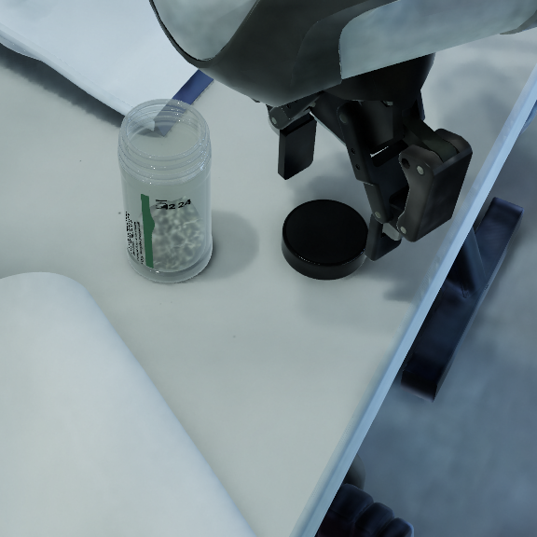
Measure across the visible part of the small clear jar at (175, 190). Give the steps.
Physical size ≈ 4.6 cm
Edge pixels: (122, 191), (210, 190)
Apparent size = √((210 - 122)² + (191 - 190)²) = 88 px
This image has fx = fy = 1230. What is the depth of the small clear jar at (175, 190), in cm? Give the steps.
Depth = focal length × physical size / apparent size = 1230 × 4.6 / 88 = 64.3 cm
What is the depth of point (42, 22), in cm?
79.6
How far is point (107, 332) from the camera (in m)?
0.61
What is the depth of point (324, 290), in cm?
68.9
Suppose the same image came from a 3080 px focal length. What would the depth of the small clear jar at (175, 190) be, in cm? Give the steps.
Depth = focal length × physical size / apparent size = 3080 × 4.6 / 88 = 161.0 cm
